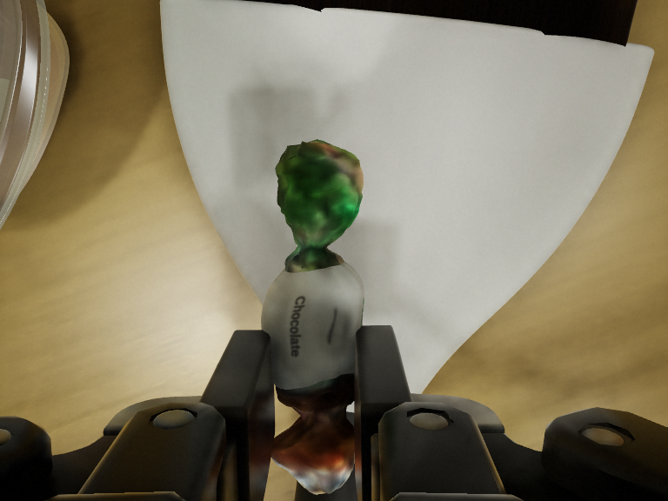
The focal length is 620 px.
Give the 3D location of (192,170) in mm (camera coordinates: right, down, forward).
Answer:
(-44, -25, 191)

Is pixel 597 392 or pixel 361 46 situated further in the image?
pixel 597 392

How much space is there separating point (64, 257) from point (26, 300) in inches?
0.85

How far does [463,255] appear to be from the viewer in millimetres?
187

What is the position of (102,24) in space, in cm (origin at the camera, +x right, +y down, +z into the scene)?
(-7.6, -7.4, 20.3)

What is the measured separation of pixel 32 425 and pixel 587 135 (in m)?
0.166

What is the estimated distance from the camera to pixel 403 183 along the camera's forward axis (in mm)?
181

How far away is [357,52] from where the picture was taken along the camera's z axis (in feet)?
0.573

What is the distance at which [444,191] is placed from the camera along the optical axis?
0.597ft

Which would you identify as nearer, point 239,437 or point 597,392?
point 239,437

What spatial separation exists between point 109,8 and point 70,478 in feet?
0.574

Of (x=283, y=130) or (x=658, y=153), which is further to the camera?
(x=658, y=153)

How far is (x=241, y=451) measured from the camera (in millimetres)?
81

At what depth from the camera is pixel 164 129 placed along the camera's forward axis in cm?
20.9

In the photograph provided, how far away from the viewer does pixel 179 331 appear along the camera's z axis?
221 mm

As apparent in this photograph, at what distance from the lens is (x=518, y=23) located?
0.174 m

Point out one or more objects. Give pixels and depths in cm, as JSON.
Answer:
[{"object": "wrapped candy", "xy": [321, 284], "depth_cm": 11.1}]

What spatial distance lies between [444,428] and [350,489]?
0.462 feet
